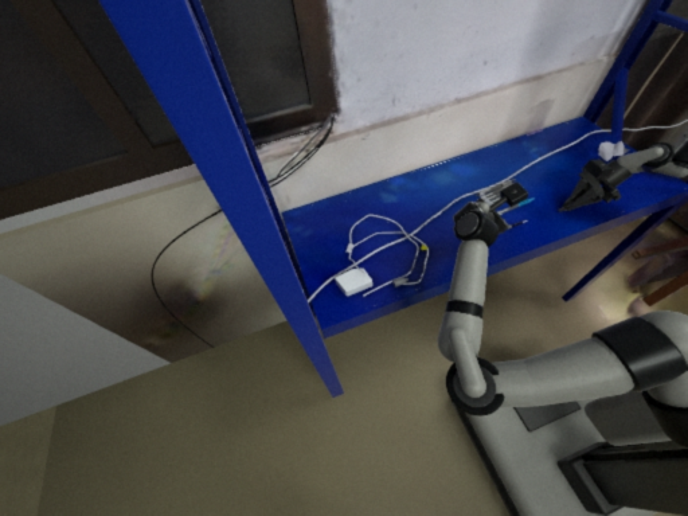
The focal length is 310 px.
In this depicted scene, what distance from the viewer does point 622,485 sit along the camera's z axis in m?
0.741

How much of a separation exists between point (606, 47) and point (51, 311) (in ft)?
6.017

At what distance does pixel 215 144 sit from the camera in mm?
292

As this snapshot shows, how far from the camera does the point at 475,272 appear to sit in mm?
552

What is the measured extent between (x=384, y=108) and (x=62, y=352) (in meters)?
1.356

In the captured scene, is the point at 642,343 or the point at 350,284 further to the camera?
the point at 350,284

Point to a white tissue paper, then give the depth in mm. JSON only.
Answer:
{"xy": [608, 151], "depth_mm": 926}

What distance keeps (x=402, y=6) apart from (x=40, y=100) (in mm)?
724

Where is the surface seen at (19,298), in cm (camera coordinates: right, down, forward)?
(-89.8, 11.3, 85.0)

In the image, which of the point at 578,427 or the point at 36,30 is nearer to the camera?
the point at 36,30

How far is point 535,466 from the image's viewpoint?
932 mm

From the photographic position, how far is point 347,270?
79.2cm

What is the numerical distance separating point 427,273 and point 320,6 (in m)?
0.609

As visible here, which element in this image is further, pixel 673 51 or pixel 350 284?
pixel 673 51

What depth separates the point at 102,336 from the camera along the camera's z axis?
1.099 meters

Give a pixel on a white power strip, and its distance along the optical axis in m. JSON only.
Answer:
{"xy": [355, 281], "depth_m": 0.740}

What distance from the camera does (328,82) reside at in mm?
709

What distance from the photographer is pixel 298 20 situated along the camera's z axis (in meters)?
0.599

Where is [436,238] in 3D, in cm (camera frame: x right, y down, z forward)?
(24.8, -5.2, 82.7)
